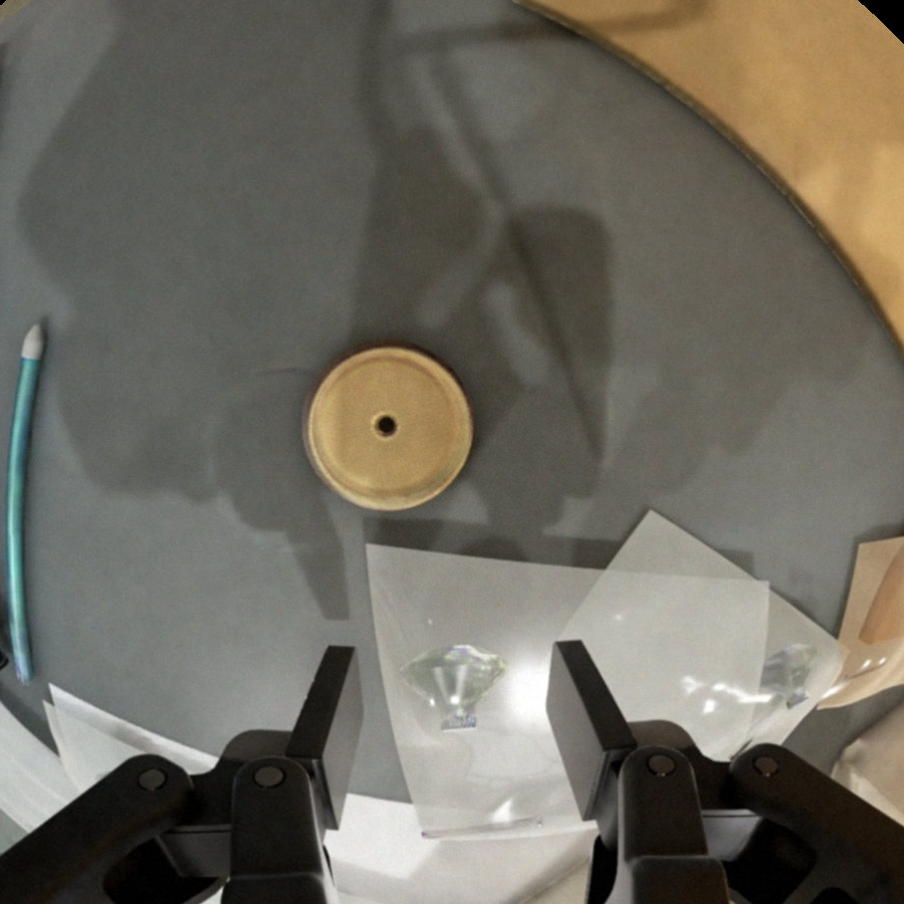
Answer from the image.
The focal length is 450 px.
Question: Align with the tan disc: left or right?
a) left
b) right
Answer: a

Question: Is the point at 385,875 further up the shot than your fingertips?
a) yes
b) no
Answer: b

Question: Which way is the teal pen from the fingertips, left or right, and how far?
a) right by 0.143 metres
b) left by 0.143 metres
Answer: b

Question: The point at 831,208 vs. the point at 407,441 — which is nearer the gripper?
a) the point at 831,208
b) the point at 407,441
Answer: b

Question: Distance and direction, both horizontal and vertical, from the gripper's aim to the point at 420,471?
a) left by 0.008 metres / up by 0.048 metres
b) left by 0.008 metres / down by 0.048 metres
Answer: a

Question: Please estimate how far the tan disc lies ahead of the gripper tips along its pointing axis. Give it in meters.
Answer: 0.013 metres.

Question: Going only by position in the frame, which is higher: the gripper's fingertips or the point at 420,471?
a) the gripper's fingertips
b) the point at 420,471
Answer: b

